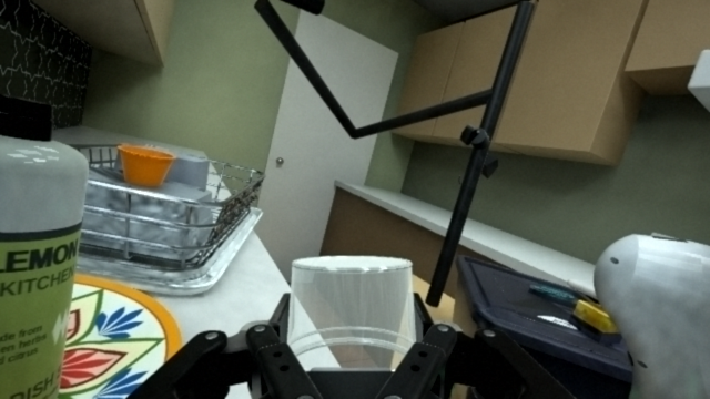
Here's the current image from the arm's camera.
Depth reading at the dish drying rack @ [195, 280] (cm)? Answer in a sentence. Answer: Its depth is about 42.1 cm.
From the camera's point of view, is the spot at [10, 91] more than 70 cm away? Answer: Yes
Based on this photo, what's the distance between the dish drying rack @ [195, 280] and the spot at [272, 376] (cm)? Answer in a sentence. Answer: It comes to 37.1 cm.
How far is the spot at [93, 203] from where the picture was taken (cm)? Answer in a sentence. Answer: That's 41.5 cm.
How far away from the viewer does the spot at [28, 62] sit (cm)? Tell me briefly. Answer: 106.0 cm or so.
